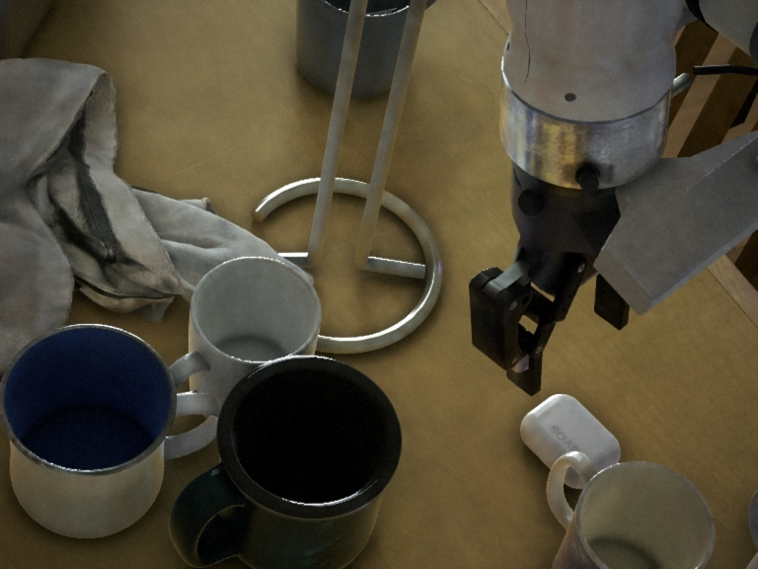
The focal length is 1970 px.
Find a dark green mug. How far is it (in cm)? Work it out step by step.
Position in the image: (292, 484)
Opposite edges: (249, 565), (348, 364)
Apparent size = sqrt((348 - 249)^2 + (565 - 364)^2) = 224 px
Actual size ≈ 13.0 cm
Depth = focal length * actual size / apparent size = 1970 * 13.0 / 224 = 114.3 cm
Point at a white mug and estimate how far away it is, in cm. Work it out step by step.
Position in the image: (94, 441)
Opposite edges: (18, 500), (156, 351)
Apparent size = sqrt((156 - 18)^2 + (500 - 351)^2) = 203 px
Actual size ≈ 11.8 cm
Depth = focal length * actual size / apparent size = 1970 * 11.8 / 203 = 114.5 cm
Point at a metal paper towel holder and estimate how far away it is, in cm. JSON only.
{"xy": [367, 262], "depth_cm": 126.3}
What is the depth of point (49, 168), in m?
1.246
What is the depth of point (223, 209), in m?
1.289
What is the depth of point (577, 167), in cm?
99.3
